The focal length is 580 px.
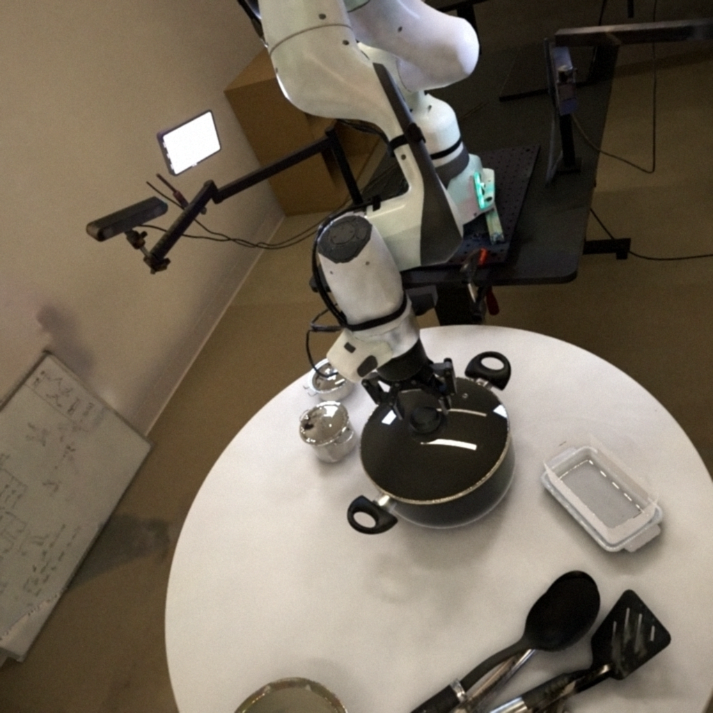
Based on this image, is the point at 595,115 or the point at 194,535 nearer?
the point at 194,535

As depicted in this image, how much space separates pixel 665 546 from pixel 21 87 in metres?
2.32

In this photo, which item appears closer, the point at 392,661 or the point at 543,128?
the point at 392,661

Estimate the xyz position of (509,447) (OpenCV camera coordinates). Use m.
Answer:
(0.232, 0.138, 0.879)

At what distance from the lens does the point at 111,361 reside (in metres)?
2.33

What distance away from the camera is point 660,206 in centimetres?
237.1

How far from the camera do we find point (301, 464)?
3.684 feet

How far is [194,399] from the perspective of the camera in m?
2.54

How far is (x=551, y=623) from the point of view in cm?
77.2

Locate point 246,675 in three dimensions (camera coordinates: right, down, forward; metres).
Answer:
(-0.166, 0.483, 0.875)

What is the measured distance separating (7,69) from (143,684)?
2.03m

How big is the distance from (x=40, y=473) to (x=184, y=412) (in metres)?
0.63

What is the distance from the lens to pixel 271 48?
71.6 cm

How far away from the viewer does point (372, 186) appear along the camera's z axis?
1574 millimetres

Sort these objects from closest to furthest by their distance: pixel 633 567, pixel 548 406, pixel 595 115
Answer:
1. pixel 633 567
2. pixel 548 406
3. pixel 595 115

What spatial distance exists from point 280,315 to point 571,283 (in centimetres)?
130.7

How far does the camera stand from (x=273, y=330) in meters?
2.69

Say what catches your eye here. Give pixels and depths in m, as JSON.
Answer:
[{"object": "slotted turner", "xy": [647, 647], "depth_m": 0.680}, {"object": "clear plastic container", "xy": [573, 460], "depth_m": 0.909}, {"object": "black pot", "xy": [464, 507], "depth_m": 0.858}]
